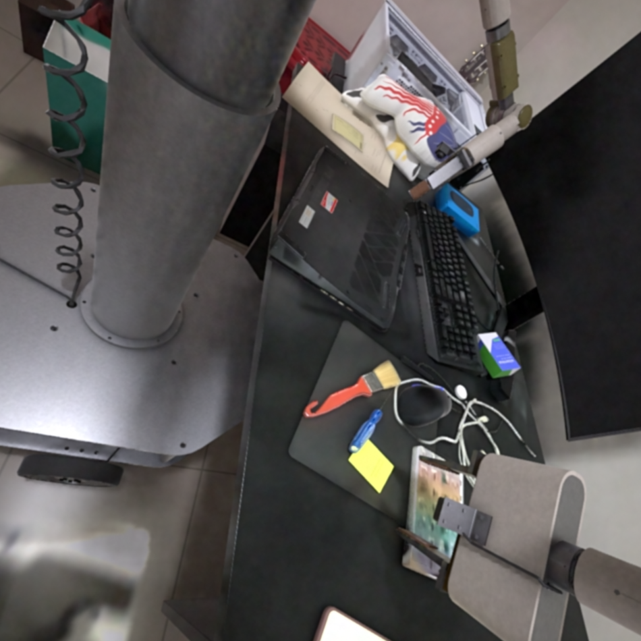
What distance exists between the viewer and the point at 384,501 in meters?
0.461

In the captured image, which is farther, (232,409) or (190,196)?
(232,409)

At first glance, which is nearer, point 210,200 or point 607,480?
point 210,200

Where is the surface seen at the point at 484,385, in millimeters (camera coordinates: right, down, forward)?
(365, 149, 725)

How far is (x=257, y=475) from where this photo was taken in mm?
394

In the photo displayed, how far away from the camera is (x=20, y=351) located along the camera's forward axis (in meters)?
0.661

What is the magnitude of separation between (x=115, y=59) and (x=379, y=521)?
589mm

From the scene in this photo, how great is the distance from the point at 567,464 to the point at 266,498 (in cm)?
75.9

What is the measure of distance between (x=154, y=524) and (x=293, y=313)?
2.657 ft

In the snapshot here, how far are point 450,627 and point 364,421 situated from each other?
12.04 inches

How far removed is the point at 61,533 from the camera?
835mm

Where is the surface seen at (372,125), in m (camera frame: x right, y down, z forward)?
(0.144, -0.500, 0.944)

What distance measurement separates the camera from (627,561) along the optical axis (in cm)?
59.6

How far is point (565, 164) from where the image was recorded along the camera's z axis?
2.675ft

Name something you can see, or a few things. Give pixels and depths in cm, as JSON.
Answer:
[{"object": "cream paper sheet", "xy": [305, 98], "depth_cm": 82.2}, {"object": "black mouse", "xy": [422, 412], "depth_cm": 53.1}, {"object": "black laptop", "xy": [332, 202], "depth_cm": 66.8}, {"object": "black keyboard", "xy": [435, 232], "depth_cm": 84.0}]

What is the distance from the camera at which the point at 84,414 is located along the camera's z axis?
66.2 centimetres

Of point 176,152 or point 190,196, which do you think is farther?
point 190,196

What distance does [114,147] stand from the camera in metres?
0.416
